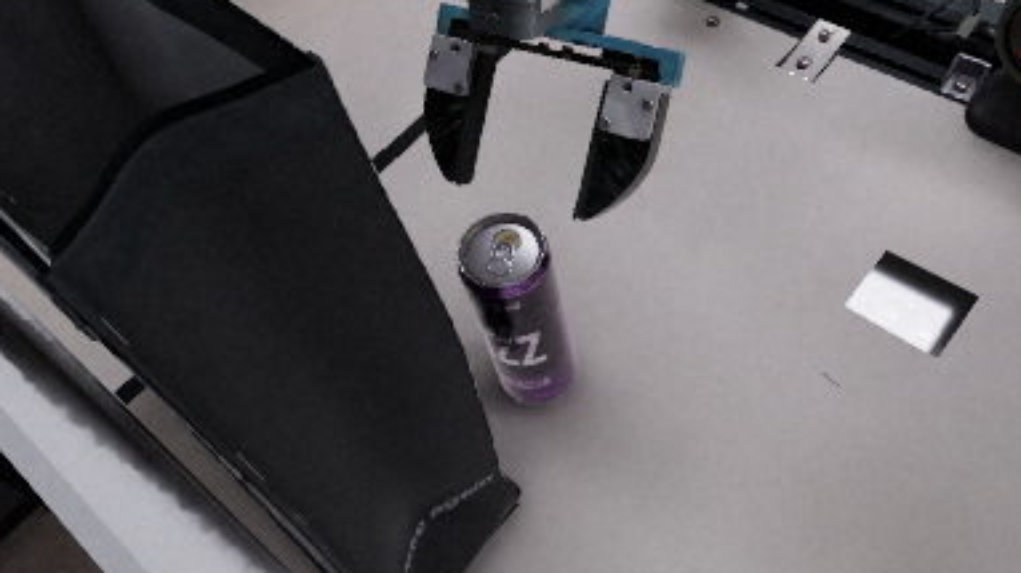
the purple can at [515, 259] grip opening	54 millimetres
the purple can at [515, 259] range from camera	550 millimetres
